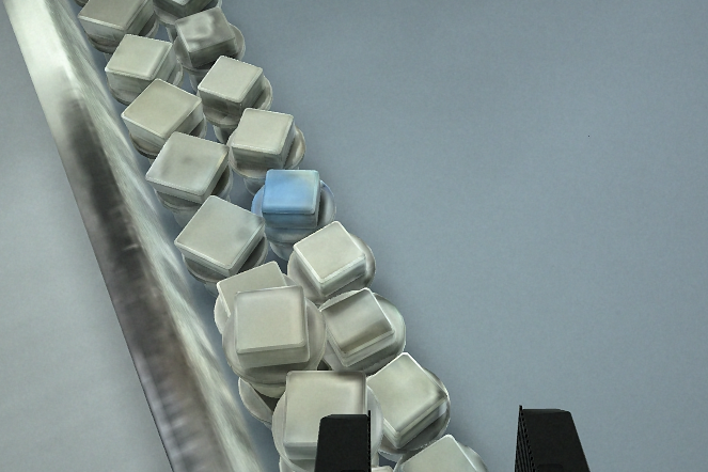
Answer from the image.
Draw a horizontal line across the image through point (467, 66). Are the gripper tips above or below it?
below
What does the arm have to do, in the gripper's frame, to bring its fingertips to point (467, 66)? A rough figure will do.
right: 2cm, then up: 0cm, then forward: 21cm
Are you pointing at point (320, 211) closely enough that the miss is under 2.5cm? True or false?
false
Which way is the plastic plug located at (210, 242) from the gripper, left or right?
left
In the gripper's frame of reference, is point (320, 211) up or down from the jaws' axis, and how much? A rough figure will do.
down: 2cm
